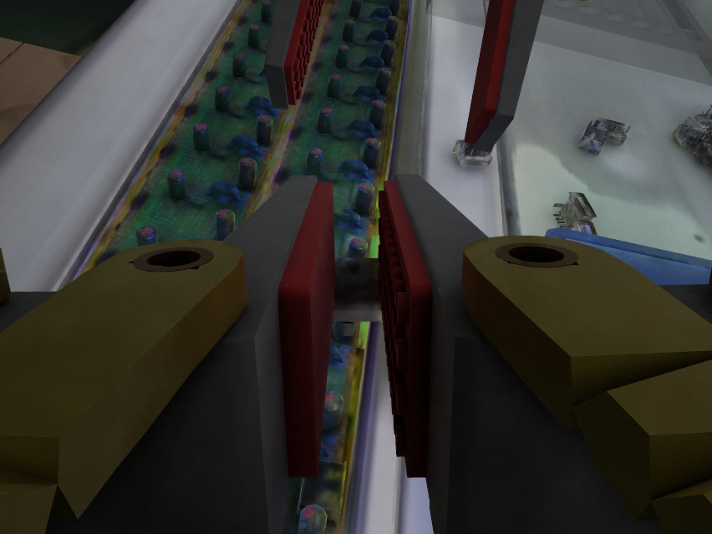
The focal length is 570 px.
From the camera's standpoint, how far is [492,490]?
0.143 ft

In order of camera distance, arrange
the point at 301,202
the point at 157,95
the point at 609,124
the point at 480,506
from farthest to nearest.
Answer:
the point at 609,124
the point at 157,95
the point at 301,202
the point at 480,506

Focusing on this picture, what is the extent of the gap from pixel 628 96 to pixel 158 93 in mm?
252

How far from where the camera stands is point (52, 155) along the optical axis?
20.9 centimetres

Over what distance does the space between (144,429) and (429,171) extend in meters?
0.221

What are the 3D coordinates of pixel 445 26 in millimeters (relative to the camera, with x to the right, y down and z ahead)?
(53, -143, 338)

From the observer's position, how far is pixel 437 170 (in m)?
0.242

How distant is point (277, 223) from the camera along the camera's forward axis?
2.84 inches

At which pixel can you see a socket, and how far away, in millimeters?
(580, 208), 228 millimeters

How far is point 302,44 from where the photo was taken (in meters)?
0.148

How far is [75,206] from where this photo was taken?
193 millimetres

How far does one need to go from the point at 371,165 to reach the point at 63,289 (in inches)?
8.35

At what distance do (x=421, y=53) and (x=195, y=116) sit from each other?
0.446 feet

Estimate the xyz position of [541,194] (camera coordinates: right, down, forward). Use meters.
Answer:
(0.079, -0.031, 0.243)

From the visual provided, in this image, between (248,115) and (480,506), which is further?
(248,115)

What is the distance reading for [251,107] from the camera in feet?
0.836

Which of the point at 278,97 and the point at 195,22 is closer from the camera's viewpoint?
the point at 278,97

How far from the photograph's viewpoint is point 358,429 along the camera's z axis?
0.159 metres
